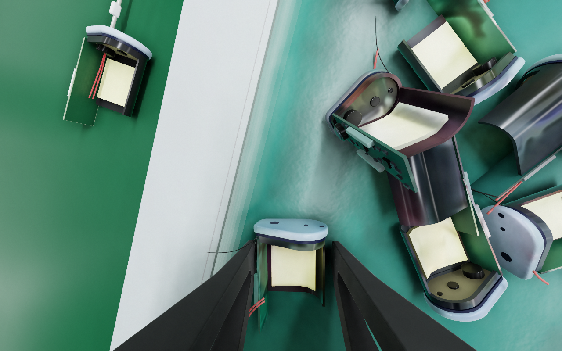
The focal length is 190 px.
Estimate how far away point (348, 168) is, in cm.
10.2
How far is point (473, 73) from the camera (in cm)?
9.4
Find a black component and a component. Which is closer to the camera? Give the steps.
Black component: at (539, 101), depth ≈ 7.6 cm
Component: at (281, 248), depth ≈ 10.3 cm
Compare the depths: 7.6 < 10.3
Closer: black component
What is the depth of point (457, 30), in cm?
9.3
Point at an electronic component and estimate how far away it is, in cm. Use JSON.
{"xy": [109, 81], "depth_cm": 11.8}
